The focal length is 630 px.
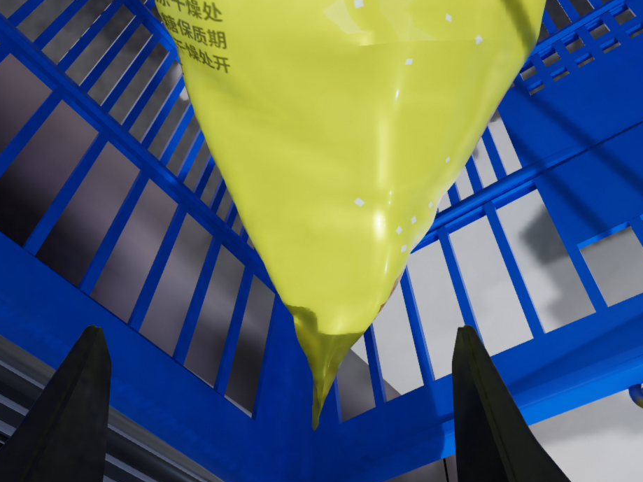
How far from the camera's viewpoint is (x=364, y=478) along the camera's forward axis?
0.690 ft

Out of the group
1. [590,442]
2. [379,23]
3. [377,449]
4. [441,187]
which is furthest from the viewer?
[590,442]

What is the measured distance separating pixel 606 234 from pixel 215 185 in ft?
0.761

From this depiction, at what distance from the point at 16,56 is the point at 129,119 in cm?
4.2

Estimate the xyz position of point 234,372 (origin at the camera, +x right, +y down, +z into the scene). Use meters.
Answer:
(-0.046, 0.070, 0.337)

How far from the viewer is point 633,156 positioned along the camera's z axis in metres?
0.206

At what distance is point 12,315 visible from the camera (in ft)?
0.545

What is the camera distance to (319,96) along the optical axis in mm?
133

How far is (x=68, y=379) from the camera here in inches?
4.49

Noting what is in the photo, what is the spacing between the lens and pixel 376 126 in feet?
0.440

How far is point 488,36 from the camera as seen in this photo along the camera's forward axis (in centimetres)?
13.2

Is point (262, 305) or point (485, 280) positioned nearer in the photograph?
point (262, 305)

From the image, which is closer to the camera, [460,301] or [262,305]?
[460,301]

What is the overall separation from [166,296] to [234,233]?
0.289 feet

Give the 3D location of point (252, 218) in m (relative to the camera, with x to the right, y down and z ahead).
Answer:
(-0.017, -0.005, 0.153)

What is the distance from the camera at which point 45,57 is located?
0.660 feet

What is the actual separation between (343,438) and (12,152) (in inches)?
5.54
